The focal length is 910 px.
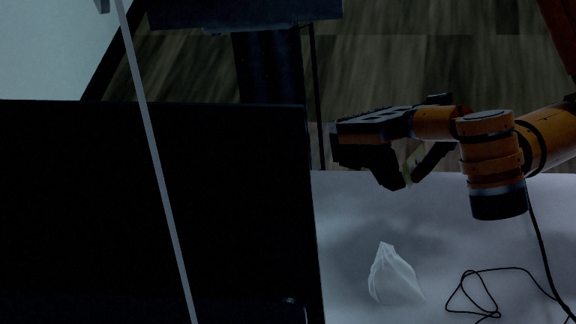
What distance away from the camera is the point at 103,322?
116.0cm

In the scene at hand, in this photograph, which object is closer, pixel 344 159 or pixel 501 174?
pixel 501 174

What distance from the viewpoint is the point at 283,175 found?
1102mm

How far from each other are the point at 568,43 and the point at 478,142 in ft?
0.764

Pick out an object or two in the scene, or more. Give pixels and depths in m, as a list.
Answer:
- yellow-green packet (415, 156): 1.549 m
- translucent plastic bag (403, 288): 1.422 m

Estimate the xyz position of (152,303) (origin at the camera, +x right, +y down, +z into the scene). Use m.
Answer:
(-0.168, 0.175, 1.124)

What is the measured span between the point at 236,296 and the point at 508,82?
2377 millimetres

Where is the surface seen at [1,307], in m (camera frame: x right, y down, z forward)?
(-0.369, 0.187, 1.170)

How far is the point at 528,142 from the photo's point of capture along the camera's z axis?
1.236 metres

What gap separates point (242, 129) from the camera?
1.069m

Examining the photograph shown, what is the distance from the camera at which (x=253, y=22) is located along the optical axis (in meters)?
1.552

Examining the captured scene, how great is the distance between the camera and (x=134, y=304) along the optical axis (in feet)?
3.706

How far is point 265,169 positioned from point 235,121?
76 millimetres

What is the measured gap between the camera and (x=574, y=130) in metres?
1.306

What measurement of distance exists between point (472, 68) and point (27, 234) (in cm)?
245.4

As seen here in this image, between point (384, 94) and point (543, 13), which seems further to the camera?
point (384, 94)

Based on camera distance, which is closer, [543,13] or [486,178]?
[486,178]

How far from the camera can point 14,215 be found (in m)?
1.199
